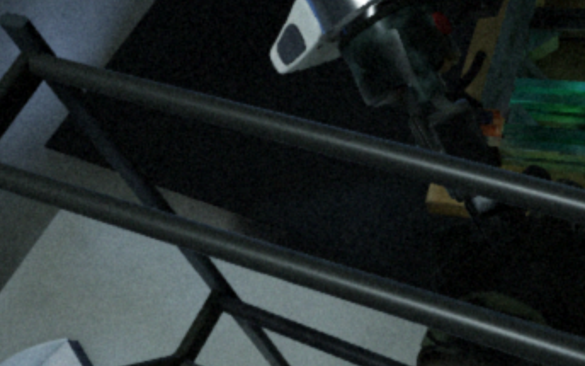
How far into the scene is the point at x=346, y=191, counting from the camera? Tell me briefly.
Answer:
Estimated at 215.5 cm.
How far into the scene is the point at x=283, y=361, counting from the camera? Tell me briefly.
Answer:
Estimated at 57.6 cm.
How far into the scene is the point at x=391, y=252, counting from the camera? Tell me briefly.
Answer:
Estimated at 202.2 cm.
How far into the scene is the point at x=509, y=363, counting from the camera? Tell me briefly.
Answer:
Estimated at 55.8 cm.
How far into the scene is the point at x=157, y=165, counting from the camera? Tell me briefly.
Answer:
Estimated at 238.5 cm.
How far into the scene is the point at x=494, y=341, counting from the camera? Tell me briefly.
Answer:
Estimated at 23.4 cm.
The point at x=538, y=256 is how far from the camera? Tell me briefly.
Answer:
61.1 cm from the camera.
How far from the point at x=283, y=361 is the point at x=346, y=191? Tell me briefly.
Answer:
Around 158.7 cm, point to point.
